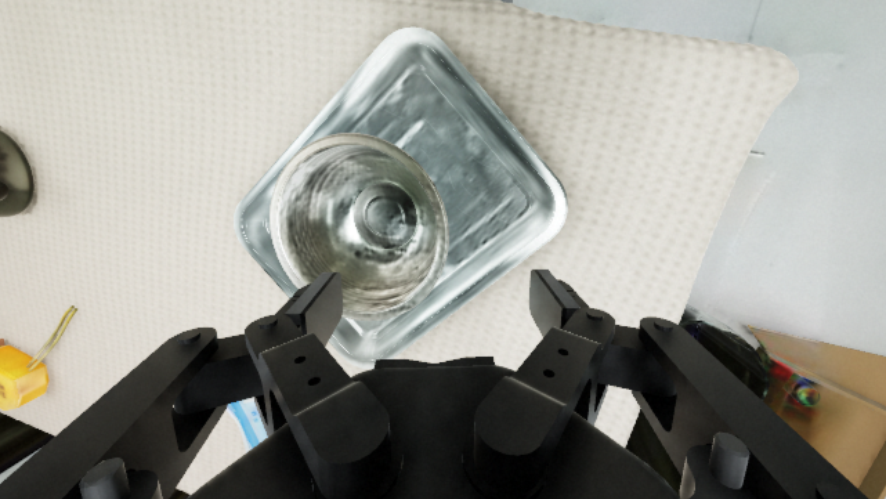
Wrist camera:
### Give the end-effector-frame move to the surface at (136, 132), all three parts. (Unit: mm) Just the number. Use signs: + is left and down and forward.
(+300, -76, +198)

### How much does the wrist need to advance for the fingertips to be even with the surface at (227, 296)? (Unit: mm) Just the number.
179

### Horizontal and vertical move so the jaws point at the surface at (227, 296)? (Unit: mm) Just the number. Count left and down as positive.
(+224, +94)

